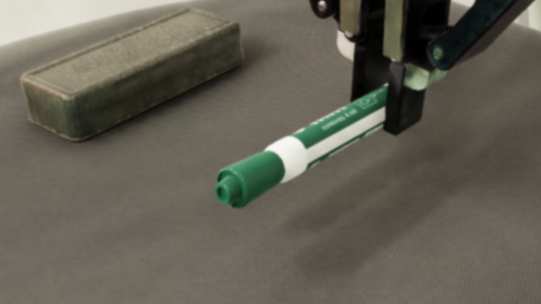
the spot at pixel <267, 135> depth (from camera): 0.44 m
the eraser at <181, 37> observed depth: 0.49 m
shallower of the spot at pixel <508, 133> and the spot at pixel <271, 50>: the spot at pixel <508, 133>
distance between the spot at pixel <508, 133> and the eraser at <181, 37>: 0.20 m
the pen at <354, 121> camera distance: 0.36 m
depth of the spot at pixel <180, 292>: 0.33 m
